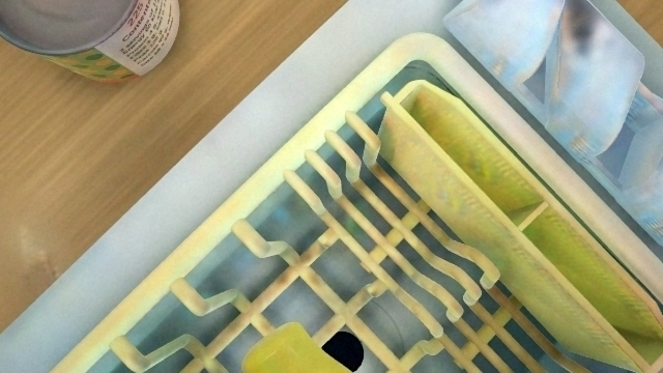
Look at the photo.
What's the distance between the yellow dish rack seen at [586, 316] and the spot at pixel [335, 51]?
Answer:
about 111 millimetres
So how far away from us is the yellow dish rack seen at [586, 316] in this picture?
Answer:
about 184 millimetres
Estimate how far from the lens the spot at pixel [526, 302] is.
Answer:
about 216 millimetres
